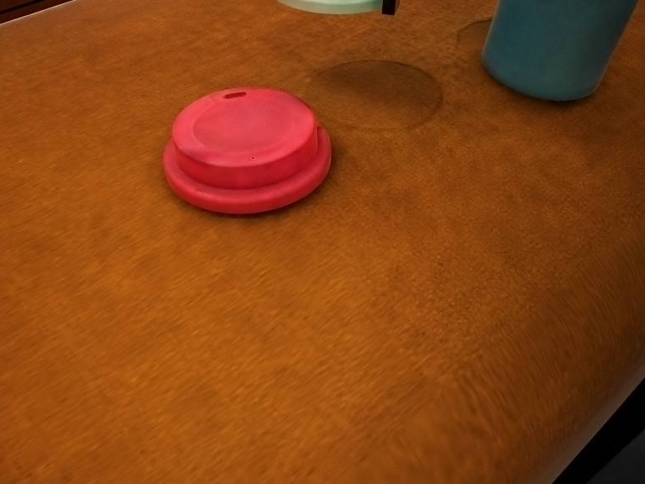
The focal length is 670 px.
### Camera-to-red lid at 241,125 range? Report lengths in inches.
It's roughly 14.9 inches from the lens.

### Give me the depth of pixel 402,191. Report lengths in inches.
Approximately 15.0 inches.

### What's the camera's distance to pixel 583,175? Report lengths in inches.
Estimated at 16.4 inches.

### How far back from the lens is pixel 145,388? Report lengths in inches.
Somewhere near 11.4 inches.

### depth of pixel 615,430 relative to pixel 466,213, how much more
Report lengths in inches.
Pixel 615,430 sits 16.7 inches further back.

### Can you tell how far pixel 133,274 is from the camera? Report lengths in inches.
It's roughly 13.0 inches from the lens.

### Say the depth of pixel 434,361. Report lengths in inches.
Close to 12.6 inches.

